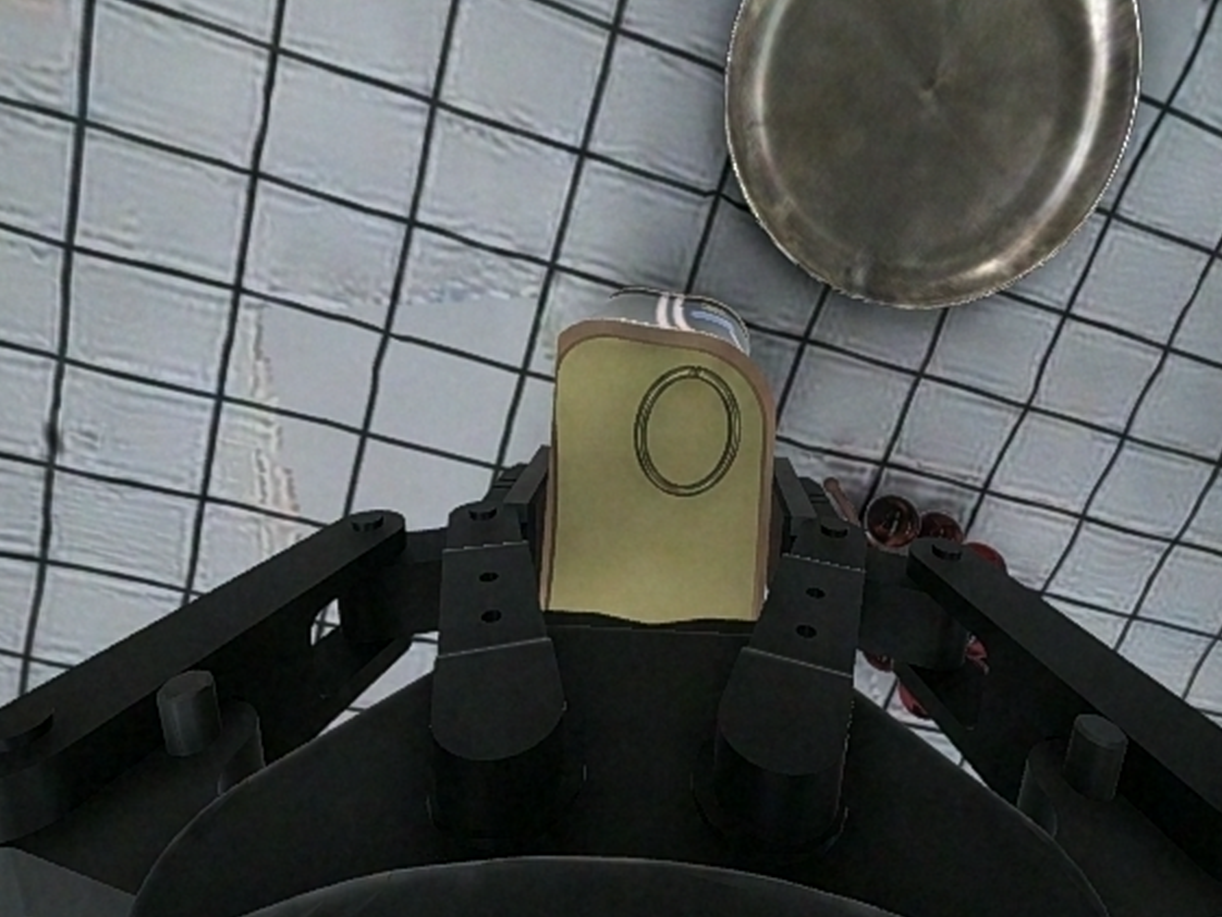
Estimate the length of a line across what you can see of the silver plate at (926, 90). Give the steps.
Physical size ≈ 13.9 cm
Opposite edges: (723, 71), (1141, 71)
Apparent size = 1141 - 723 = 418 px
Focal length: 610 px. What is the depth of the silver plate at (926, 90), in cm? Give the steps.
Distance = focal length × physical size / apparent size = 610 × 13.9 / 418 = 20.3 cm
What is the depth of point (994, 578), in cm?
9.8
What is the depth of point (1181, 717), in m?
0.071
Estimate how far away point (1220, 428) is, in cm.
25.4
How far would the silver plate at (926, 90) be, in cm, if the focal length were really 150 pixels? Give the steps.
Distance = focal length × physical size / apparent size = 150 × 13.9 / 418 = 5.0 cm
